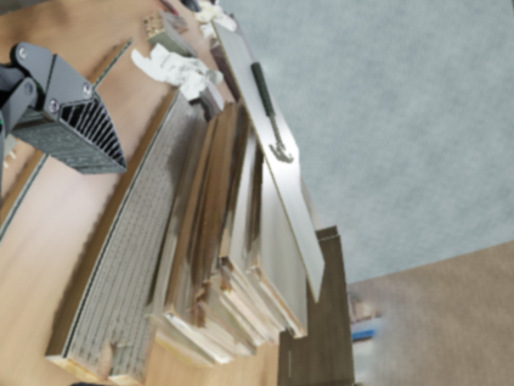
Checking: how far is the spot at (88, 296) from my camera right now?
Answer: The camera sees the spot at (88, 296) at a depth of 48.0 centimetres.
depth from camera for the spot at (167, 303)
Answer: Measured from the camera, the spot at (167, 303) is 60.5 centimetres away.
Is the spot at (88, 296) to the gripper's left or to its right?
Answer: To reach the spot at (88, 296), the hand has to go left.
Should the arm shift up or down, in the image from its camera, to be aimed at the spot at (88, 296)?
Answer: To aim directly at the spot at (88, 296), the end effector must shift, in its own camera frame, down.
